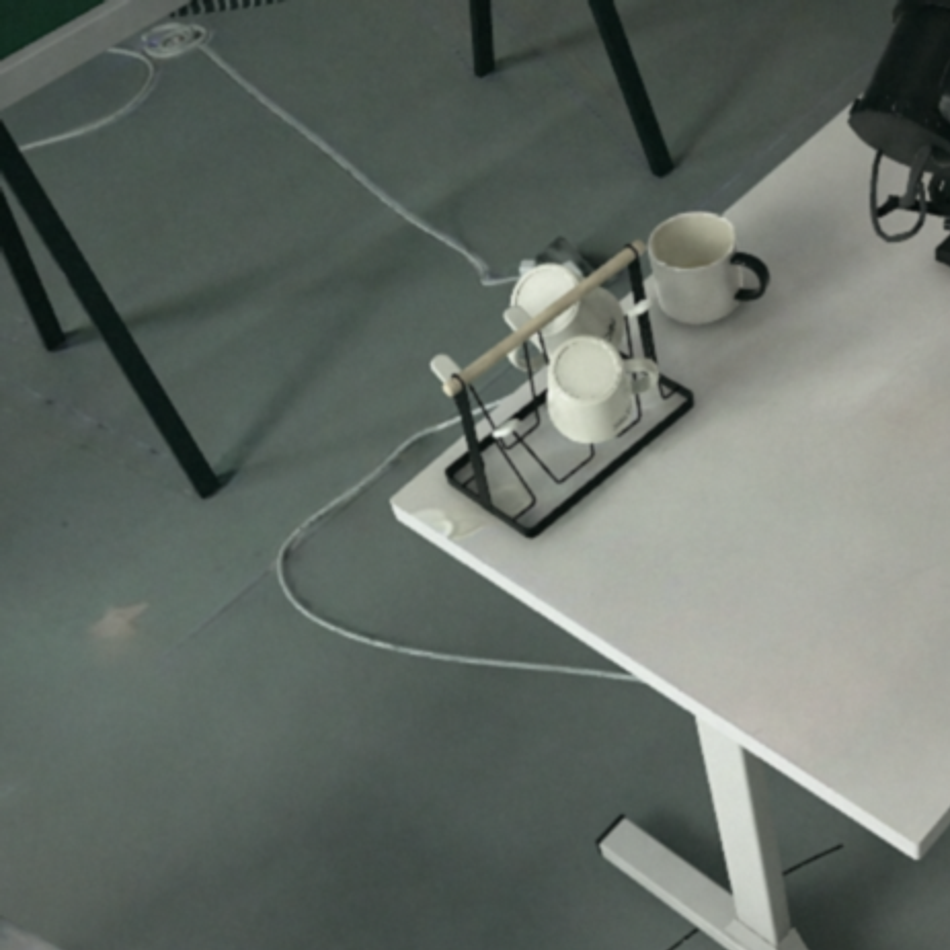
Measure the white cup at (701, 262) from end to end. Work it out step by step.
True size ≈ 11.0 cm
Edges: (678, 215), (727, 313)
Size in pixels = √((727 − 678)² + (313 − 215)²) = 110 px
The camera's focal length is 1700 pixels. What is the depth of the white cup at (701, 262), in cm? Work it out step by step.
Depth = focal length × true size ÷ size in pixels = 1700 × 11.0 ÷ 110 = 170.0 cm
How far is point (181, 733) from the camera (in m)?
2.383
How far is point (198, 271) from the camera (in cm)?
305.8
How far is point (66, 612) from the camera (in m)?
2.562
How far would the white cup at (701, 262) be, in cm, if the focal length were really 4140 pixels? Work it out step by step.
Depth = focal length × true size ÷ size in pixels = 4140 × 11.0 ÷ 110 = 414.0 cm
